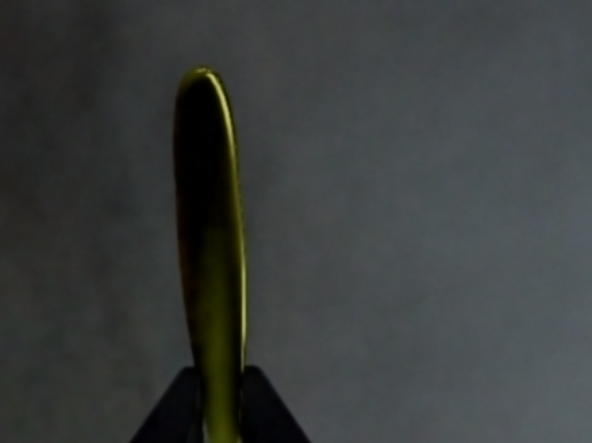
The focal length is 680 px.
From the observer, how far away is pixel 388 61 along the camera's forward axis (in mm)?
122

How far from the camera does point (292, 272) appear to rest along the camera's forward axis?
0.149 meters

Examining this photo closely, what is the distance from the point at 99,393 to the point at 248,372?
8.0cm

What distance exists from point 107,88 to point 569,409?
145 millimetres

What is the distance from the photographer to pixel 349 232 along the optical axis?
0.473 ft

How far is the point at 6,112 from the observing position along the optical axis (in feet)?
0.395

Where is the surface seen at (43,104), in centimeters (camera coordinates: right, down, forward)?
(-4.7, -2.1, 12.0)

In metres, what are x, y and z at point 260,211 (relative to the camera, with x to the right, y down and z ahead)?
(-0.008, -0.002, 0.139)

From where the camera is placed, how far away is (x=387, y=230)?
144mm

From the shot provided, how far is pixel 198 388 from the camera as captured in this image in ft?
0.323

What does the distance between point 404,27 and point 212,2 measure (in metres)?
0.033

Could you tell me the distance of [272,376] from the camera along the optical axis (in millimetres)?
170

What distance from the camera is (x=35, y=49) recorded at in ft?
0.374
